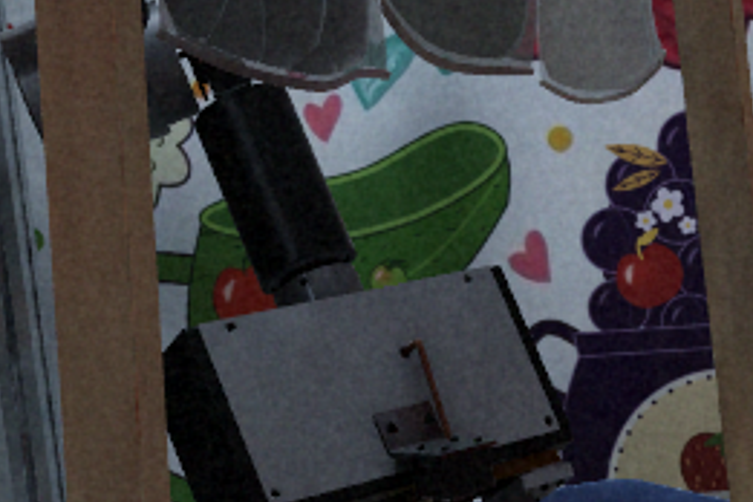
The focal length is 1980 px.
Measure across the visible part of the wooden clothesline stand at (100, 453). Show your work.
Physical size ~ 3.0 cm
Opposite edges: (64, 456), (167, 449)
Size in pixels = sqrt((167 - 64)**2 + (456 - 449)**2) = 103 px
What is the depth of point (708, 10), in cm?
83.5
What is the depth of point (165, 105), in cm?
82.1
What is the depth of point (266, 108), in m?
0.812
